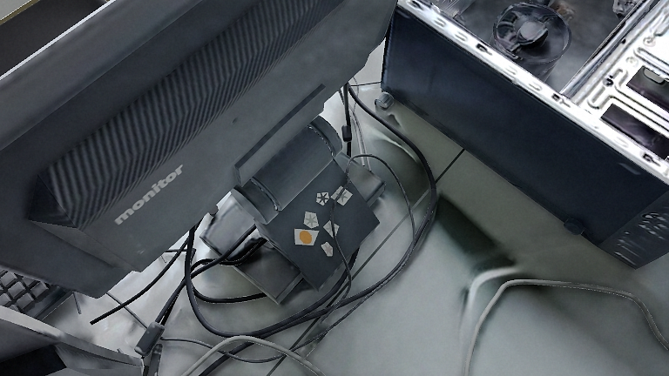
Question: In this picture, how far from the camera is the cable connector at x=157, y=359?
A) 807 mm
B) 548 mm
Answer: B

Question: Looking at this photo, what's the depth of the thin cable at x=322, y=332?
A) 827 mm
B) 555 mm
Answer: B

Question: i need the depth for point x=519, y=42
A) 641 mm
B) 1376 mm
Answer: A

